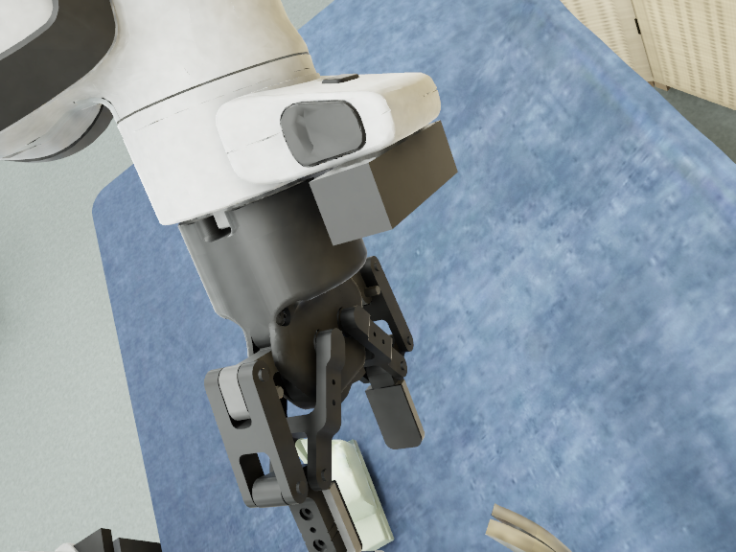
Query: I need the depth offset of the spot at pixel (51, 475) relative to the spot at pixel (673, 91), please.
Result: 0.477 m
Query: Estimate depth: the spot at pixel (20, 146).
Result: 0.297 m
Query: Check which of the spot at pixel (613, 480) and the spot at pixel (470, 258) is farther from the camera.
Result: the spot at pixel (470, 258)
Query: how far is the spot at pixel (470, 258) from the spot at pixel (20, 146) in real life
Result: 0.548 m
Query: How far off is the spot at pixel (469, 336) from whoever took this picture?
Result: 0.748 m
Query: Camera distance of the spot at pixel (490, 269)?
Result: 0.766 m
Query: Please estimate how far the spot at pixel (51, 475) lies from the spot at pixel (613, 480).
Result: 1.836 m
